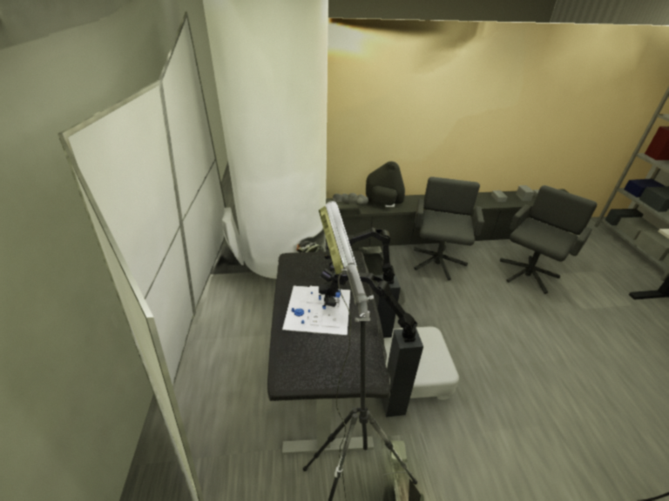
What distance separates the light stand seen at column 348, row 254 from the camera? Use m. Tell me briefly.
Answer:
1.61 m, roughly.
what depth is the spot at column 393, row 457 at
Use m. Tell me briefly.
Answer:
2.32 m or so.
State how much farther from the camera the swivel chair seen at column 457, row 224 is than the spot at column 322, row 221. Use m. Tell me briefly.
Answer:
The swivel chair seen at column 457, row 224 sits 1.84 m further back.
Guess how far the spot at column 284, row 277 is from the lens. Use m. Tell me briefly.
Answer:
I'd estimate 2.57 m.
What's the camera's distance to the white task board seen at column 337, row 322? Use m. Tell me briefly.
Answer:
I'd estimate 2.24 m.
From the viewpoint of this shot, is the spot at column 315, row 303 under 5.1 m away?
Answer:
Yes
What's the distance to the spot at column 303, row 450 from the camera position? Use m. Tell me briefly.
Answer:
2.35 m from the camera.
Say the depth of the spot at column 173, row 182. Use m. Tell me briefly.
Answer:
Estimated at 2.50 m.
